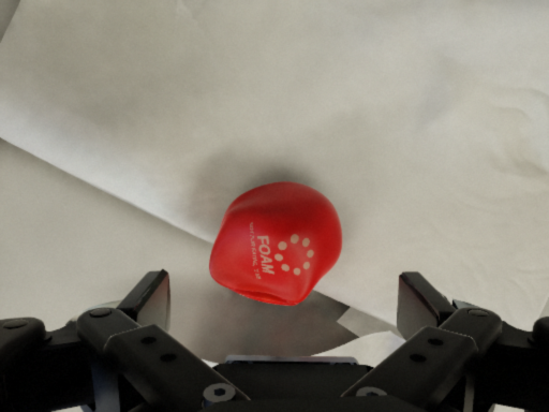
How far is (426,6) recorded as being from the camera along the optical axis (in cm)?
21.6

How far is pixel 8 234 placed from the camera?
0.820 ft

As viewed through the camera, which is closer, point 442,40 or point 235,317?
point 442,40

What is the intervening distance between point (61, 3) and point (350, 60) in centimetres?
13.1

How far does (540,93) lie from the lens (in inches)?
9.06

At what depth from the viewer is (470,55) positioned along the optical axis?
0.741 feet

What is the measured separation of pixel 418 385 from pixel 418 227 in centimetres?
16.3

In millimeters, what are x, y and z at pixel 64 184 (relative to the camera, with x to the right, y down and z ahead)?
(-107, -11, 245)

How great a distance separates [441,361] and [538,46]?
186mm

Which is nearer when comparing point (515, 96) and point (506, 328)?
point (506, 328)

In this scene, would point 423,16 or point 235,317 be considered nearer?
point 423,16

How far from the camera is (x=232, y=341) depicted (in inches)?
10.35

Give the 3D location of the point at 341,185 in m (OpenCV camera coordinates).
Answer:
(0.034, -0.010, 0.240)

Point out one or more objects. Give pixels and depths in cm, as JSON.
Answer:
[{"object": "red foam ball", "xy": [260, 263], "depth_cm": 20.6}]

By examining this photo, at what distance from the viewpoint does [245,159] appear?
0.237 meters

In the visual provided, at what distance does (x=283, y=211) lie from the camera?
19.9 centimetres

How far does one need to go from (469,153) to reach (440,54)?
5.0 centimetres

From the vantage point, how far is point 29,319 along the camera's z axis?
0.120 meters
